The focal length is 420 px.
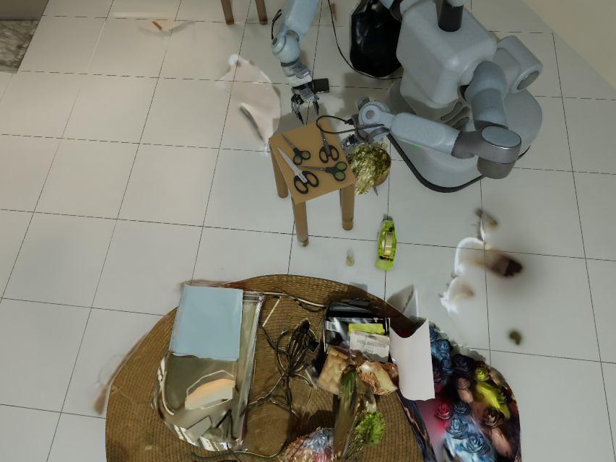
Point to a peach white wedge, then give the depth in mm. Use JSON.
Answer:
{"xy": [193, 401], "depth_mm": 1587}

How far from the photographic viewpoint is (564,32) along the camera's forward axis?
2.26 metres

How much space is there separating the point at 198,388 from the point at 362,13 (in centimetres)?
196.0

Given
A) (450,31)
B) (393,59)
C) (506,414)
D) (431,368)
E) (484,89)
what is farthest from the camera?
(393,59)

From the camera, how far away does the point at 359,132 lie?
4.344 feet

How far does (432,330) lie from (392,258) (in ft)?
1.08

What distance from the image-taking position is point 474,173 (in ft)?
6.00

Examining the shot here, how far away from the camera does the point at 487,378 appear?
1.53 meters

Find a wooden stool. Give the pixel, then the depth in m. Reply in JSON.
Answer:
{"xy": [309, 142], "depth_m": 1.590}

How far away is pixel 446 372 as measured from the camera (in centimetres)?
156.4

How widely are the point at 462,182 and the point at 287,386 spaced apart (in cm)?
116.3

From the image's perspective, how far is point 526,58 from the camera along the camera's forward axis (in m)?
1.69

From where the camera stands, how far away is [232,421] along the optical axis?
64.00 inches

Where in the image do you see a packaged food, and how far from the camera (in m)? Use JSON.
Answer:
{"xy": [378, 375], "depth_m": 1.452}

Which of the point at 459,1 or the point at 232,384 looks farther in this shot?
the point at 232,384

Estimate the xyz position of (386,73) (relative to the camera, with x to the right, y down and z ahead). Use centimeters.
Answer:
(41.6, -83.6, 220.0)

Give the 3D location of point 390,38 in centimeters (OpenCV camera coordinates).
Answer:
(42.6, -99.8, 215.4)

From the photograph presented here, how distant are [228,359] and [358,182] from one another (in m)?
0.94

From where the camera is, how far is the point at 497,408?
1529 millimetres

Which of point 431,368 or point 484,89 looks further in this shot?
point 431,368
